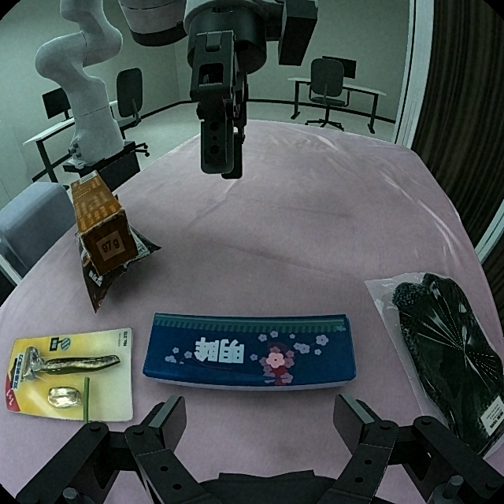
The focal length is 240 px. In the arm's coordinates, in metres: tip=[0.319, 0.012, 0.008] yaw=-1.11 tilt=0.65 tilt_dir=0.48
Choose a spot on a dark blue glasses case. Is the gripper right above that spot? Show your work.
Dark blue glasses case: at (175, 349)
Spot straight below the gripper: (259, 416)
Offset right in the picture ≈ -0.064 m
Offset up in the picture ≈ 0.046 m
Picture right, in the arm's axes = (cos(yaw), sin(yaw)) = (cos(-1.11), sin(-1.11)) = (0.445, -0.896)
Picture up, in the arm's axes = (-sin(yaw), cos(yaw)) = (0.896, 0.445)
Move = offset right × picture right + offset up × picture up = -0.064 × (0.445, -0.896) + 0.046 × (0.896, 0.445) = (0.013, 0.078) m
New position = tip + move = (0.319, 0.012) + (0.013, 0.078) = (0.332, 0.090) m
Length of the move = √(0.013² + 0.078²) = 0.079 m
Lined up (within 0.02 m)? 0.079 ≥ 0.02, so no
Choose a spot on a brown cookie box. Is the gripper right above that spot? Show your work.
Brown cookie box: at (106, 231)
Spot straight below the gripper: (259, 416)
Offset right in the picture ≈ -0.132 m
Offset up in the picture ≈ 0.124 m
Picture right, in the arm's axes = (cos(yaw), sin(yaw)) = (cos(-1.11), sin(-1.11)) = (0.445, -0.896)
Picture up, in the arm's axes = (-sin(yaw), cos(yaw)) = (0.896, 0.445)
Move = offset right × picture right + offset up × picture up = -0.132 × (0.445, -0.896) + 0.124 × (0.896, 0.445) = (0.052, 0.173) m
New position = tip + move = (0.319, 0.012) + (0.052, 0.173) = (0.371, 0.185) m
Length of the move = √(0.052² + 0.173²) = 0.181 m
Lined up (within 0.02 m)? 0.181 ≥ 0.02, so no
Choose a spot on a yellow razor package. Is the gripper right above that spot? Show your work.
Yellow razor package: at (57, 391)
Spot straight below the gripper: (259, 416)
Offset right in the picture ≈ -0.191 m
Offset up in the picture ≈ -0.011 m, ignoring height (the point only appears above the landing spot because of the viewpoint)
Picture right, in the arm's axes = (cos(yaw), sin(yaw)) = (cos(-1.11), sin(-1.11)) = (0.445, -0.896)
Picture up, in the arm's axes = (-sin(yaw), cos(yaw)) = (0.896, 0.445)
Move = offset right × picture right + offset up × picture up = -0.191 × (0.445, -0.896) + (-0.011) × (0.896, 0.445) = (-0.095, 0.166) m
New position = tip + move = (0.319, 0.012) + (-0.095, 0.166) = (0.224, 0.178) m
Length of the move = √((-0.095)² + 0.166²) = 0.191 m
Lined up (within 0.02 m)? 0.191 ≥ 0.02, so no
